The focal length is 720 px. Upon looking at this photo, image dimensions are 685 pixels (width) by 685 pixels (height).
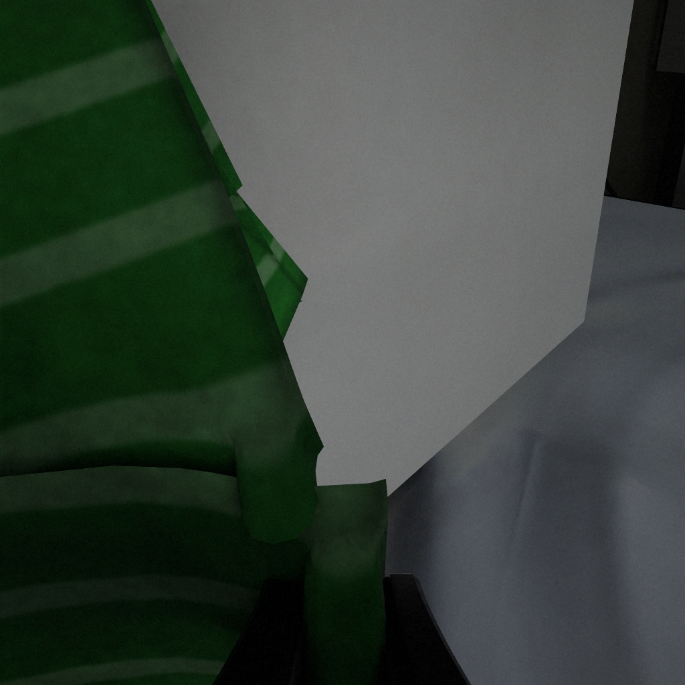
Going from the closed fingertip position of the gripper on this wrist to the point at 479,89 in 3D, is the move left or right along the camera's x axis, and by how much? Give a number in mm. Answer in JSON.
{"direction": "right", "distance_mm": 106}

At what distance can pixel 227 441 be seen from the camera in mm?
110

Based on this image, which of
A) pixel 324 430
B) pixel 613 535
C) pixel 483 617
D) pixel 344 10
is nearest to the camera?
pixel 344 10

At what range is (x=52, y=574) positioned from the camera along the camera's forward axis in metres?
0.121

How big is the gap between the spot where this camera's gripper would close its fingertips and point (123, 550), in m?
0.039

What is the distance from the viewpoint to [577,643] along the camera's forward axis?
30.44 inches

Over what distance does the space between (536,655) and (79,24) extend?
31.20 inches

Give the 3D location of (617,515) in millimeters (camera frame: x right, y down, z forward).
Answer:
(345, 217, 909)

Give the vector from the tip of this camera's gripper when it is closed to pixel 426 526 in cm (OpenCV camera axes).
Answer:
(10.2, 17.3, 75.4)

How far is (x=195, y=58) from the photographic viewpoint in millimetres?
347

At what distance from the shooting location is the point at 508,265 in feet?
2.277

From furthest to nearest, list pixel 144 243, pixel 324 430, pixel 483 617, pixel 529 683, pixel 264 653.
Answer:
pixel 483 617 → pixel 529 683 → pixel 324 430 → pixel 144 243 → pixel 264 653

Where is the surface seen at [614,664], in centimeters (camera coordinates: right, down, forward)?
(28.0, 33.1, 74.5)

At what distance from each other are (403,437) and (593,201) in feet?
1.272

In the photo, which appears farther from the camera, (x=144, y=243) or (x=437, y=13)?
(x=437, y=13)

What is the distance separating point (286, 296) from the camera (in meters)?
0.226

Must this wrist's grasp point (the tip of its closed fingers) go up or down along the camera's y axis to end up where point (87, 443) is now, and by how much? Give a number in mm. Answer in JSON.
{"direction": "up", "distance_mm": 33}

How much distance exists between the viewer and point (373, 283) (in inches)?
20.56

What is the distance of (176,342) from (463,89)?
48.0 cm

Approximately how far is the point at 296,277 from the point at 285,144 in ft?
0.671

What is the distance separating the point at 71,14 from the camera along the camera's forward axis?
0.121 metres

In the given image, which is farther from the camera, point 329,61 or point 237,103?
point 329,61

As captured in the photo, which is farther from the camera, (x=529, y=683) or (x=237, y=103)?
(x=529, y=683)

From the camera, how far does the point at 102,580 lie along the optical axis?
0.123 meters

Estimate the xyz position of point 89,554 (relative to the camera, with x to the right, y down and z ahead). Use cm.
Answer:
(-4.2, 3.5, 11.9)

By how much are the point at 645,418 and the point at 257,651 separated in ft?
3.827

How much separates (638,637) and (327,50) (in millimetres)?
676
